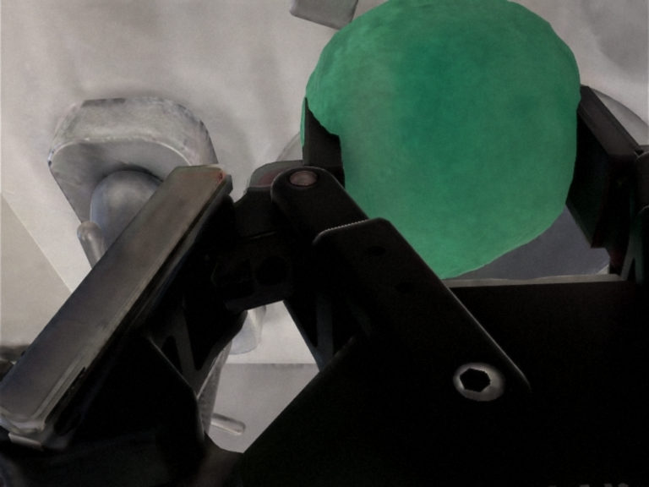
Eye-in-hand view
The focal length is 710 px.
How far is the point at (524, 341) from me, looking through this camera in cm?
9.3 cm.
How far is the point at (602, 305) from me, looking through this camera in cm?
9.9 cm.
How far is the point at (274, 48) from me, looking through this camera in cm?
23.3 cm.
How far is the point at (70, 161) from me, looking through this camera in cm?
25.4 cm.
